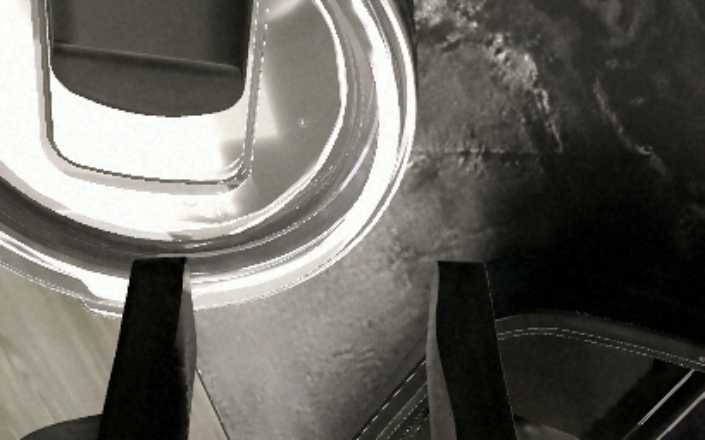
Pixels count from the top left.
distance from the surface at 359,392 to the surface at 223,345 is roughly 5.5 cm
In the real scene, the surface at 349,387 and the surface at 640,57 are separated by 16.3 cm, point to point.
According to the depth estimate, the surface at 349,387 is 36.0 cm from the camera.
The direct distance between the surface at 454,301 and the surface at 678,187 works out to 19.2 cm.
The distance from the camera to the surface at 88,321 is 161.7 cm.
